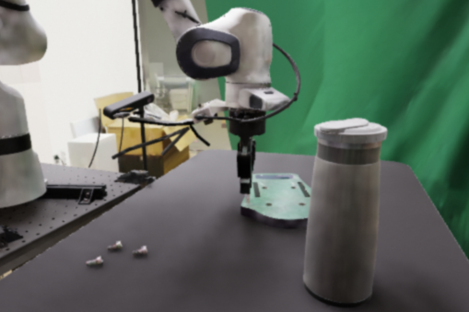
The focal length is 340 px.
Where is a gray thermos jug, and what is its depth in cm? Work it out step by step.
Position in the image: (348, 180)
Opposite edges: (307, 220), (377, 225)
Size in the image = √((377 - 307)² + (225 - 220)²) = 70 px
Actual size ≈ 8.7 cm
Distance from the camera = focal length × actual size / size in the image = 340 × 8.7 / 70 = 42.3 cm
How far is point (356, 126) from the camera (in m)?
0.41
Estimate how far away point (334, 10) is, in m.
1.12
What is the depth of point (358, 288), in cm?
44.3
